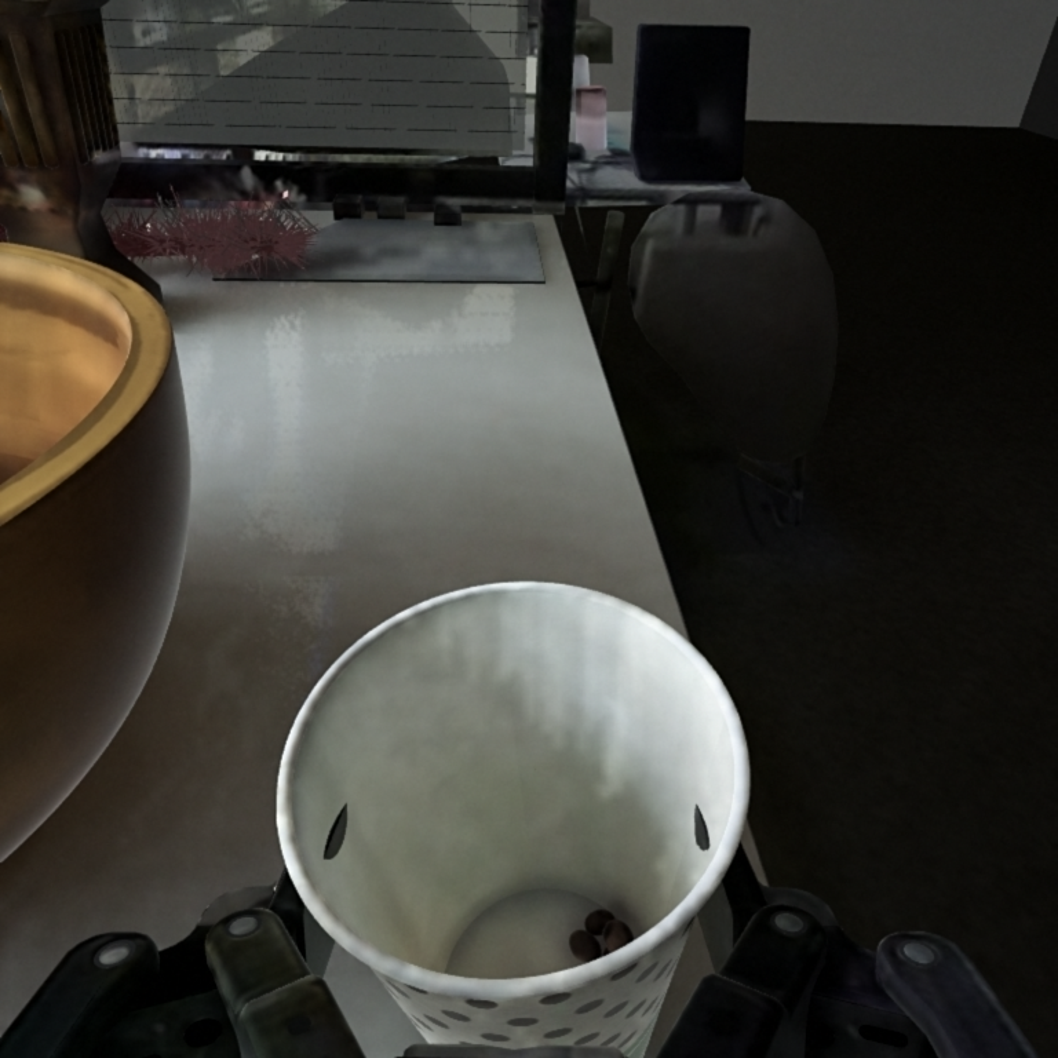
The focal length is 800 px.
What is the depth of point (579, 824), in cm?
22.3
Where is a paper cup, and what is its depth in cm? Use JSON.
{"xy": [458, 761], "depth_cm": 20.6}
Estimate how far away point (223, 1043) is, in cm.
12.8
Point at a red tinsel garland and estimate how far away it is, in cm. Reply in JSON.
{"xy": [137, 243], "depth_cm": 70.1}
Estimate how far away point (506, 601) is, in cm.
18.7
